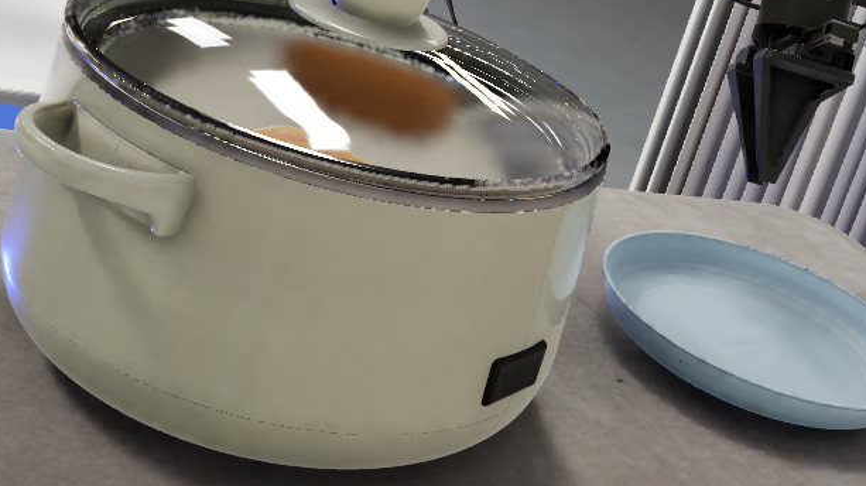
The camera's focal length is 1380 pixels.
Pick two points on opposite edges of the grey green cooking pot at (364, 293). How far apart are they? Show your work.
Physical span ≈ 22.9 cm
Endpoints: (8, 202), (559, 343)
Span in the image = sqrt((559 - 8)^2 + (343 - 202)^2) = 569 px
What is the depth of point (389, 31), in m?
0.574
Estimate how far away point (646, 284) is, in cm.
83.7
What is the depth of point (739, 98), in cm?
90.3
